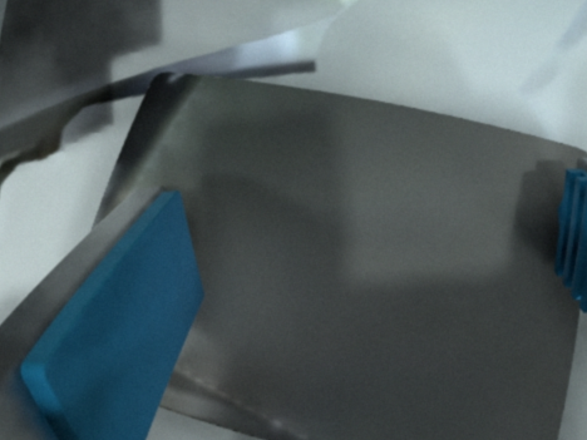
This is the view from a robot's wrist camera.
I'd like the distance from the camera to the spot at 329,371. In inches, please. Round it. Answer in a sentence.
The spot at 329,371 has a depth from the camera of 3 inches.
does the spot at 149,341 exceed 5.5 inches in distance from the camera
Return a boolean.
False
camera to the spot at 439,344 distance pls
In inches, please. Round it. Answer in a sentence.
Looking through the camera, the spot at 439,344 is about 3 inches away.
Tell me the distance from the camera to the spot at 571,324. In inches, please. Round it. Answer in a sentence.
Measured from the camera, the spot at 571,324 is 3 inches away.
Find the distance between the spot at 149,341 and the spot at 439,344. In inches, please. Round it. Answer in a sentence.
distance from the spot at 149,341 to the spot at 439,344 is roughly 2 inches
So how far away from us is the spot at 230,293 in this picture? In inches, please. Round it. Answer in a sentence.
The distance from the camera to the spot at 230,293 comes out to 4 inches.
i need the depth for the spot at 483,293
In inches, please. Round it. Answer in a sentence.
Measured from the camera, the spot at 483,293 is 3 inches away.
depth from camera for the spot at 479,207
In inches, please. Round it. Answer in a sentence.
Looking through the camera, the spot at 479,207 is about 3 inches away.
